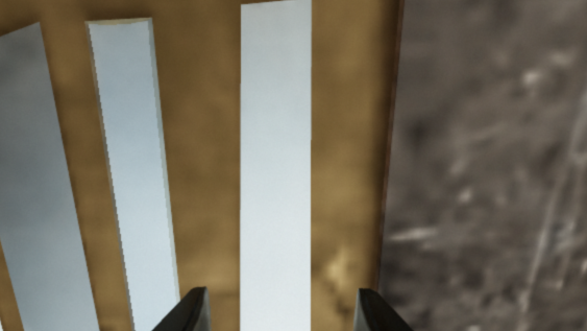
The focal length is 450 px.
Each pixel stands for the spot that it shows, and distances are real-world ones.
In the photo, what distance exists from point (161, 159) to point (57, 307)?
6.3 cm

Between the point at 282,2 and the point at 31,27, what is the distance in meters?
0.064

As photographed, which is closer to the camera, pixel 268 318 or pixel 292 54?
pixel 292 54

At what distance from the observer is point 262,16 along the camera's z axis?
116 mm

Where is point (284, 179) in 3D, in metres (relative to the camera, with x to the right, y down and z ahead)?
(-0.003, 0.004, 0.134)

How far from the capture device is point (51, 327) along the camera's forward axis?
0.475 ft

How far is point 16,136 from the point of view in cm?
12.1

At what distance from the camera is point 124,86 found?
11.9cm

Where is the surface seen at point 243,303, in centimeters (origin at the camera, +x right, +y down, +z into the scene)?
(-1.7, 4.6, 14.9)

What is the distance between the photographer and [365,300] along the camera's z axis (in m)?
0.092

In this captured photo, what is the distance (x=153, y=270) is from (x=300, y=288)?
4.8 cm

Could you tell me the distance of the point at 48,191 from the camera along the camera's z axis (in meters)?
0.128

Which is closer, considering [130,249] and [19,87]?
[19,87]

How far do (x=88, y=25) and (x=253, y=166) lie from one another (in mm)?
57

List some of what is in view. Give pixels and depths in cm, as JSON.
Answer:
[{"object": "long narrow offcut", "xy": [50, 316], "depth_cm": 14.3}, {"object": "strip", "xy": [144, 167], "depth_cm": 12.8}]

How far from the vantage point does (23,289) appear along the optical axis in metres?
0.139

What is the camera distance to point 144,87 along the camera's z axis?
119 mm

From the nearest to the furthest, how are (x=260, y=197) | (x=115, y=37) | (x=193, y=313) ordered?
(x=193, y=313) → (x=115, y=37) → (x=260, y=197)
